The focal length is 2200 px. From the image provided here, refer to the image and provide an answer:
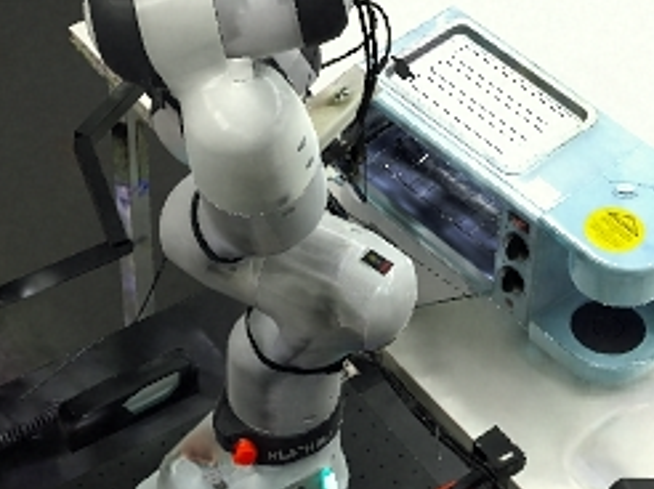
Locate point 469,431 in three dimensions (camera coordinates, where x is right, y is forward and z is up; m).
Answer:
(0.157, 2.427, -0.207)

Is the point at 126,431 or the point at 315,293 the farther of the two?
the point at 126,431

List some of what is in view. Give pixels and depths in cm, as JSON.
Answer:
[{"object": "rectangular tray", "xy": [477, 83], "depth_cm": 252.5}]

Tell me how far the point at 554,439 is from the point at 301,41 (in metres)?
0.792

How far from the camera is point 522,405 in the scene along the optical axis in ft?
8.053

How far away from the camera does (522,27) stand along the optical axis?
9.478ft

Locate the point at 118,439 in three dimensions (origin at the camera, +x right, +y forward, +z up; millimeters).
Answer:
(-225, 2375, -211)

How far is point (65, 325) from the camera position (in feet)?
11.570

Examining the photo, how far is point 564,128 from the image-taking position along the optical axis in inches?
97.56

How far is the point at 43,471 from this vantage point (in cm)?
234.1

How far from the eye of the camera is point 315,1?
1.752 meters

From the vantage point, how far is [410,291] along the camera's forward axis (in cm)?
199.4

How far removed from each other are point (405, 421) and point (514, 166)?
0.307 metres

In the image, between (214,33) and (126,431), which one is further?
(126,431)

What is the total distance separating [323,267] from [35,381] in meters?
0.567

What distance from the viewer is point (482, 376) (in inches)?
97.73

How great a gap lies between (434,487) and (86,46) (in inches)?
33.07
